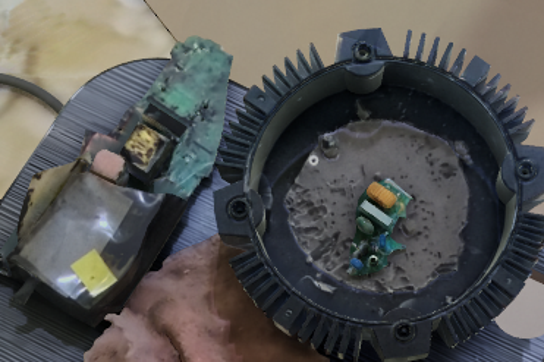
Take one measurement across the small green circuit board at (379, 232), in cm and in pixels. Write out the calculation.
True size ≈ 5.3 cm
Edges: (374, 272), (388, 179)
Apparent size = √((388 - 374)² + (272 - 179)²) = 94 px
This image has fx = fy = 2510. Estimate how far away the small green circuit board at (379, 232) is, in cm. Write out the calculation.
Distance = focal length · true size / apparent size = 2510 · 5.3 / 94 = 141.5 cm
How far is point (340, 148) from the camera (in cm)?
139.4
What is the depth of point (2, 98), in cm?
175.6
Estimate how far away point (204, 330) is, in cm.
137.1
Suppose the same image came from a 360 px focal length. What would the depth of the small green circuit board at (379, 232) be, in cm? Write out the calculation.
Distance = focal length · true size / apparent size = 360 · 5.3 / 94 = 20.3 cm
